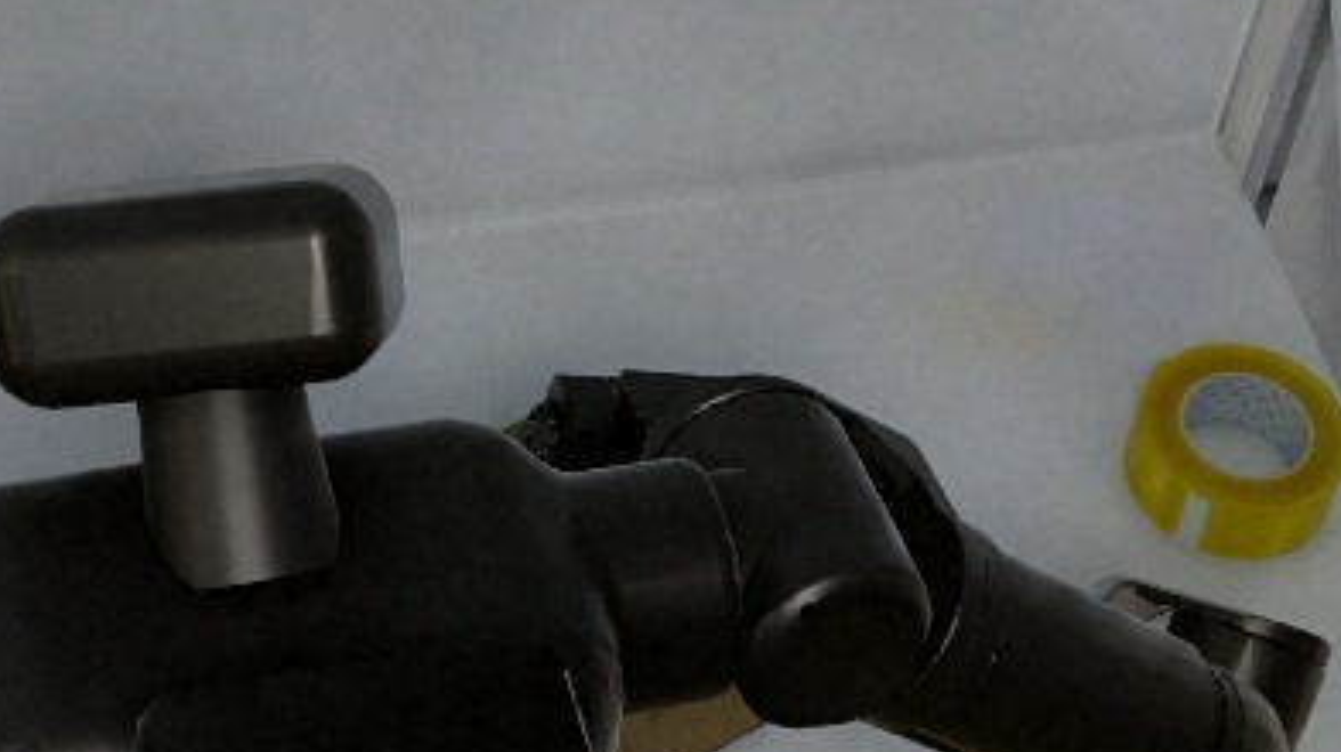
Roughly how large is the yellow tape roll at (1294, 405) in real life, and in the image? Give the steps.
Actual span ~ 12.7 cm
Edge pixels: (1132, 417), (1340, 486)
Span in pixels = sqrt((1340 - 1132)**2 + (486 - 417)**2) = 219 px
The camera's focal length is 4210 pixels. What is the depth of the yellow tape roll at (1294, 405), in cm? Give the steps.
Depth = focal length * actual span / span in pixels = 4210 * 12.7 / 219 = 244.1 cm
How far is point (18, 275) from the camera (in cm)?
154.9
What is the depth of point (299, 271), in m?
1.555
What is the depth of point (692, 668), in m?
1.670
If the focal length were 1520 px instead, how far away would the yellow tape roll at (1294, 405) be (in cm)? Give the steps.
Depth = focal length * actual span / span in pixels = 1520 * 12.7 / 219 = 88.1 cm
